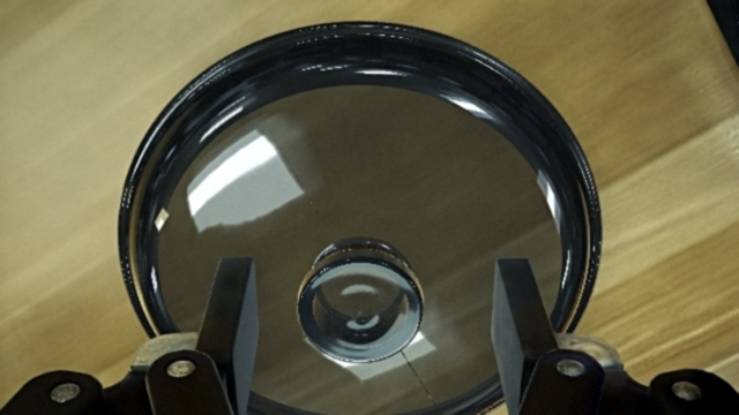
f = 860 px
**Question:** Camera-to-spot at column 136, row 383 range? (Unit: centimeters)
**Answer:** 15.4

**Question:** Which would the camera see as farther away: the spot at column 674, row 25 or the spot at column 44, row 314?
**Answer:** spot at column 44, row 314

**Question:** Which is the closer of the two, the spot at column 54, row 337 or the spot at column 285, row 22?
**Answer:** spot at column 285, row 22

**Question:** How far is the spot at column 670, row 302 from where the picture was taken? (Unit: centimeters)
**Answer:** 23.1

